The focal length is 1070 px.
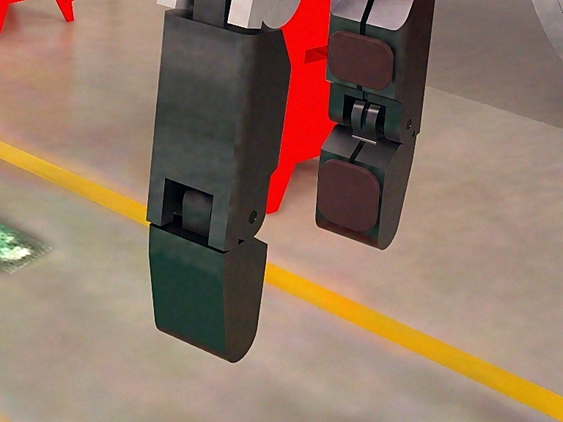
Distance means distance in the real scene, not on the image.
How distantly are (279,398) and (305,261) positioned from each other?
0.500 meters

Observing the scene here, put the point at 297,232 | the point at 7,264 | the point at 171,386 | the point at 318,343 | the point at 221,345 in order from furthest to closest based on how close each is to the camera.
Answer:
the point at 297,232 > the point at 7,264 > the point at 318,343 > the point at 171,386 > the point at 221,345

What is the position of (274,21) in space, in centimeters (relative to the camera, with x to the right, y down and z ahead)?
(-0.2, -6.1, 34.4)

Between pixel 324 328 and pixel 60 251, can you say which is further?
pixel 60 251

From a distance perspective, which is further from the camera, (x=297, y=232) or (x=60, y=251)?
(x=297, y=232)

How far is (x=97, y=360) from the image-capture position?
1.936 metres

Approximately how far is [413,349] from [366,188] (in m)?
1.614

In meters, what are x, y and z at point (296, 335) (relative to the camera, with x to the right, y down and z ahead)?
(0.029, 0.239, 2.058)

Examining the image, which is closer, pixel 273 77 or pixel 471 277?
pixel 273 77

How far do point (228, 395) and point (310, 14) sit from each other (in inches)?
36.87

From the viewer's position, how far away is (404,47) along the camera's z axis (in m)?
0.436

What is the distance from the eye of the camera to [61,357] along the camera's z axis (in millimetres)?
1938

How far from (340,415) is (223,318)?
1505 millimetres

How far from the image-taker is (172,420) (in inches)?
70.86

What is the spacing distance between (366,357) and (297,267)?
34.5 cm

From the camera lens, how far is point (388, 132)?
0.462 m

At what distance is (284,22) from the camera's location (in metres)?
0.349

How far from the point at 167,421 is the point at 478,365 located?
23.81 inches

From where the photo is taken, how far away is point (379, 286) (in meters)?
2.248

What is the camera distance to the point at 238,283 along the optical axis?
381mm

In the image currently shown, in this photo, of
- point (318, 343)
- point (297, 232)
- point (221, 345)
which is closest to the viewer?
point (221, 345)

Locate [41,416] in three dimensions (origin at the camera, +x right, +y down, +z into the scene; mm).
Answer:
(-400, 343, 1783)

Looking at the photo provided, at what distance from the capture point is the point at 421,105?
1.545 feet
